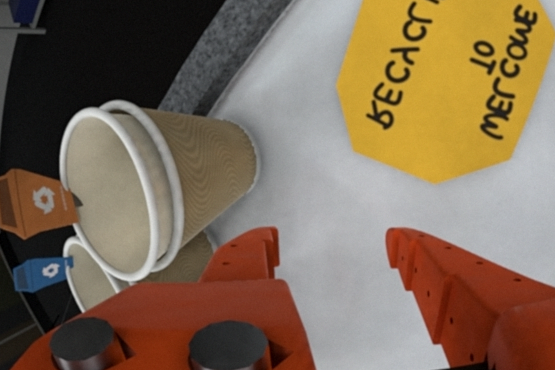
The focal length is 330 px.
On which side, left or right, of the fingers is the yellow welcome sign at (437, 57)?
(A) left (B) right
(B) right
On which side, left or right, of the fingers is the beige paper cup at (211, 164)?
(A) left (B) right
(A) left
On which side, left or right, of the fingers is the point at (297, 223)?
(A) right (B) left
(B) left
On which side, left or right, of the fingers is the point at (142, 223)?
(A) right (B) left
(B) left
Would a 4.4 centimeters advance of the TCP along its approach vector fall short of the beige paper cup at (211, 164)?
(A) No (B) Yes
(B) Yes
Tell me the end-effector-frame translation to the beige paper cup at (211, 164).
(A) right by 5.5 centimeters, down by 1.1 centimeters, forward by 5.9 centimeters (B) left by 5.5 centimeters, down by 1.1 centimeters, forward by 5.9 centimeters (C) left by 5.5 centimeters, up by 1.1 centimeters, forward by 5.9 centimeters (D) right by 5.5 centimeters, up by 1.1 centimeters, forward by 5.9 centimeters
(C) left by 5.5 centimeters, up by 1.1 centimeters, forward by 5.9 centimeters
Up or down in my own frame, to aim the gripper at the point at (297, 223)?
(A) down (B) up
(A) down
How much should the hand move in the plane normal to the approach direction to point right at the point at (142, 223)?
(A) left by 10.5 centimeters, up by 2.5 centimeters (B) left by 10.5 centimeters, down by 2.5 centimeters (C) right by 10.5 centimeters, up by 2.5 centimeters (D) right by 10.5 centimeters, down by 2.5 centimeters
(B) left by 10.5 centimeters, down by 2.5 centimeters
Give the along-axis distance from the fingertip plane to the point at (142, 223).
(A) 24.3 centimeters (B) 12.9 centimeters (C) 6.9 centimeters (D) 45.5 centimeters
(C) 6.9 centimeters
